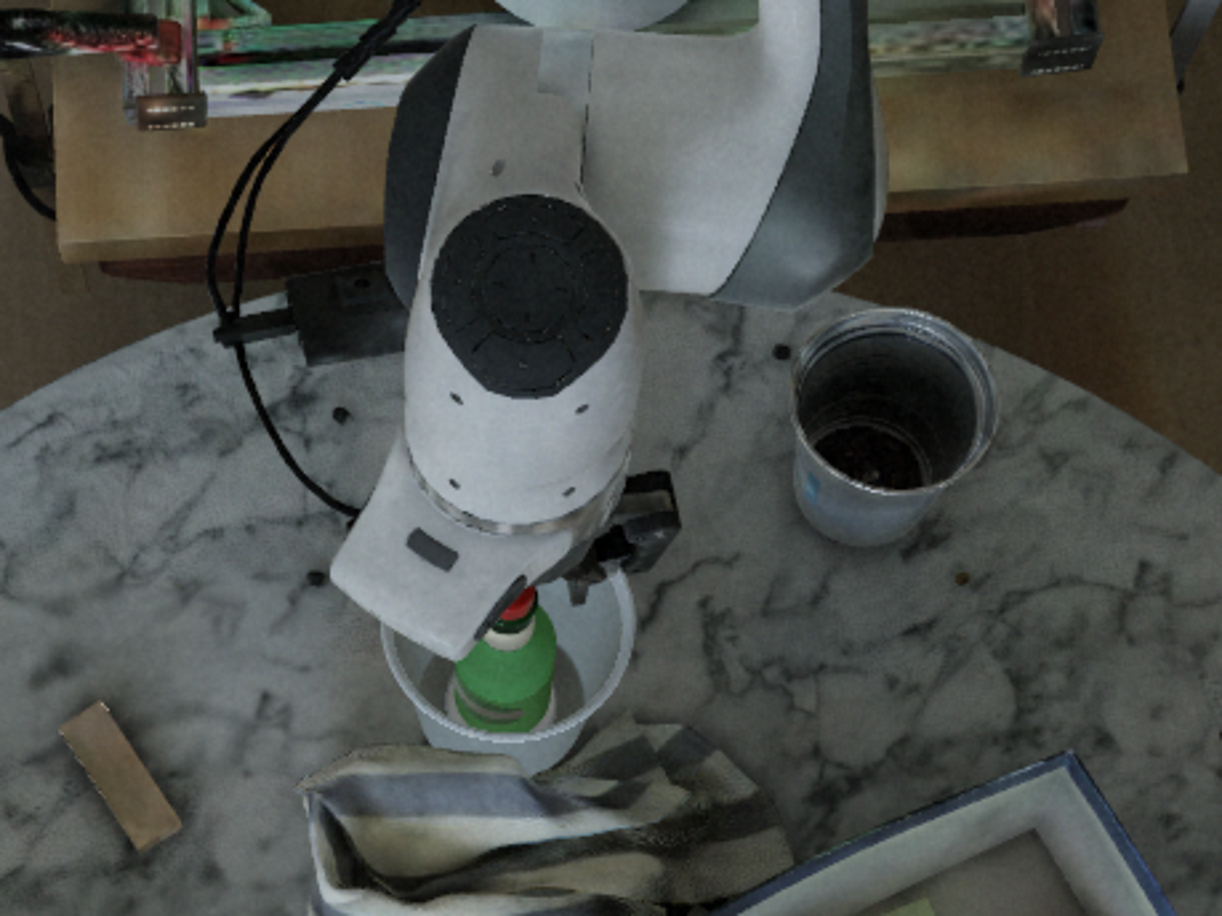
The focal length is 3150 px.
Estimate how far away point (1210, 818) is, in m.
1.540
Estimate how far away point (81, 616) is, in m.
1.612
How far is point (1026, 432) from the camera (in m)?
1.606
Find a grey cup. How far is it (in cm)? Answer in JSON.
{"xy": [893, 387], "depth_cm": 156.9}
